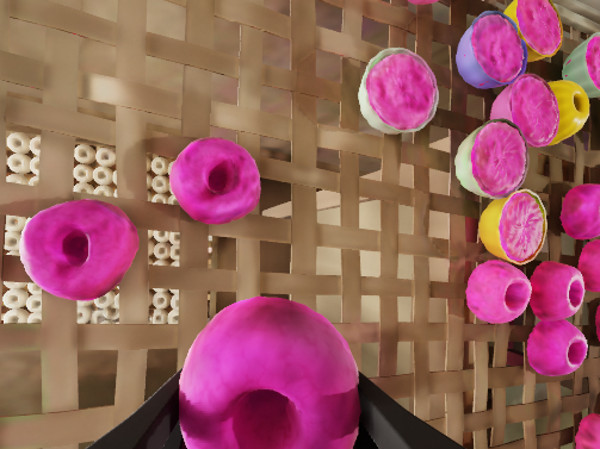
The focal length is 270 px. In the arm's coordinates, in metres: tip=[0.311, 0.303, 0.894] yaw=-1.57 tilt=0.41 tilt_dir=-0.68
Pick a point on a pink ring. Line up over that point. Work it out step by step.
Pink ring: at (63, 242)
Spot straight below the gripper: (195, 253)
Offset right in the image ≈ -0.095 m
Offset up in the image ≈ 0.049 m
Image right, in the arm's axes = (cos(yaw), sin(yaw)) = (cos(-1.57), sin(-1.57)) = (0.001, -1.000)
Image up, in the arm's axes = (-sin(yaw), cos(yaw)) = (1.000, 0.001)
Move = offset right × image right + offset up × image up = -0.095 × (0.001, -1.000) + 0.049 × (1.000, 0.001) = (0.049, 0.095) m
Goal = tip + move = (0.311, 0.303) + (0.049, 0.095) = (0.360, 0.398) m
Distance to move = √(0.049² + 0.095²) = 0.107 m
Lined up already (within 0.02 m)? 0.107 ≥ 0.02, so no
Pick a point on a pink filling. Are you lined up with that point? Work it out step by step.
Pink filling: at (494, 143)
Spot straight below the gripper: (195, 253)
Offset right in the image ≈ 0.216 m
Offset up in the image ≈ 0.126 m
Image right, in the arm's axes = (cos(yaw), sin(yaw)) = (cos(-1.57), sin(-1.57)) = (0.001, -1.000)
Image up, in the arm's axes = (-sin(yaw), cos(yaw)) = (1.000, 0.001)
Move = offset right × image right + offset up × image up = 0.216 × (0.001, -1.000) + 0.126 × (1.000, 0.001) = (0.126, -0.216) m
Goal = tip + move = (0.311, 0.303) + (0.126, -0.216) = (0.437, 0.087) m
Distance to move = √(0.126² + (-0.216)²) = 0.250 m
Lined up (within 0.02 m)? 0.250 ≥ 0.02, so no
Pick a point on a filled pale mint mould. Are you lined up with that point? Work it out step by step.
Filled pale mint mould: at (369, 111)
Spot straight below the gripper: (195, 253)
Offset right in the image ≈ 0.105 m
Offset up in the image ≈ 0.144 m
Image right, in the arm's axes = (cos(yaw), sin(yaw)) = (cos(-1.57), sin(-1.57)) = (0.001, -1.000)
Image up, in the arm's axes = (-sin(yaw), cos(yaw)) = (1.000, 0.001)
Move = offset right × image right + offset up × image up = 0.105 × (0.001, -1.000) + 0.144 × (1.000, 0.001) = (0.144, -0.105) m
Goal = tip + move = (0.311, 0.303) + (0.144, -0.105) = (0.455, 0.198) m
Distance to move = √(0.144² + (-0.105)²) = 0.178 m
Lined up (within 0.02 m)? 0.178 ≥ 0.02, so no
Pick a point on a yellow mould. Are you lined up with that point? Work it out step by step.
Yellow mould: at (569, 116)
Spot straight below the gripper: (195, 253)
Offset right in the image ≈ 0.318 m
Offset up in the image ≈ 0.161 m
Image right, in the arm's axes = (cos(yaw), sin(yaw)) = (cos(-1.57), sin(-1.57)) = (0.001, -1.000)
Image up, in the arm's axes = (-sin(yaw), cos(yaw)) = (1.000, 0.001)
Move = offset right × image right + offset up × image up = 0.318 × (0.001, -1.000) + 0.161 × (1.000, 0.001) = (0.161, -0.318) m
Goal = tip + move = (0.311, 0.303) + (0.161, -0.318) = (0.472, -0.015) m
Distance to move = √(0.161² + (-0.318)²) = 0.356 m
Lined up (within 0.02 m)? 0.356 ≥ 0.02, so no
